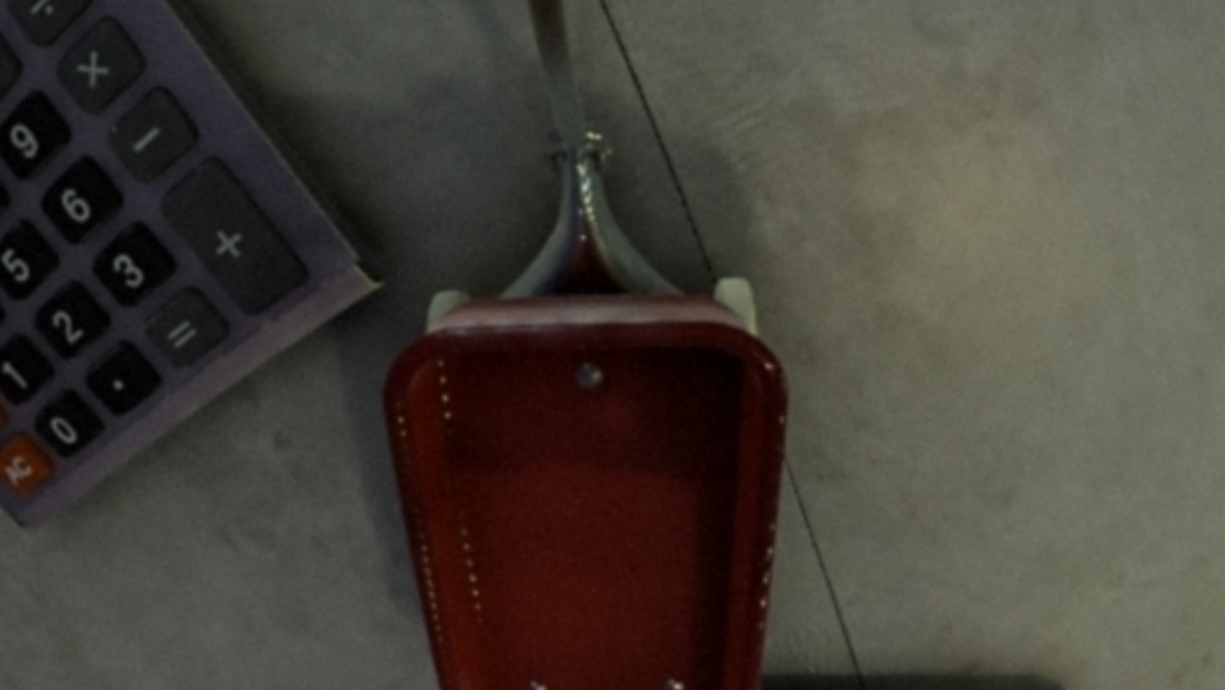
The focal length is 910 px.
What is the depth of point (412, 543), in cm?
11.9
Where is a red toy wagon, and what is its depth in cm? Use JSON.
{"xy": [571, 649], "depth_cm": 15.3}
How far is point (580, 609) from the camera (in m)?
0.148
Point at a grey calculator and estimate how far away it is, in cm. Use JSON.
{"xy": [162, 251], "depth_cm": 12.7}
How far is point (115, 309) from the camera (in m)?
0.132
